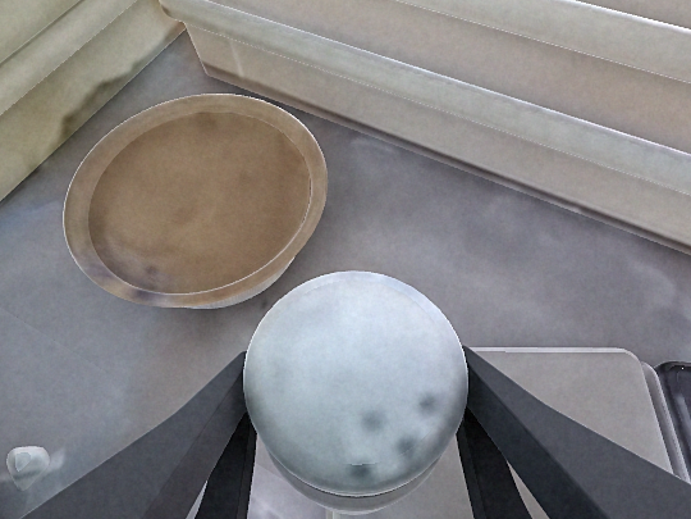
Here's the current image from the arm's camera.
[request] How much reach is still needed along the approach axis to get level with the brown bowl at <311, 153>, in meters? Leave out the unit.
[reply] 0.187
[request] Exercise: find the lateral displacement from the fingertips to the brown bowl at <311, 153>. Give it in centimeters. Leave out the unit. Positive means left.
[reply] 1.8
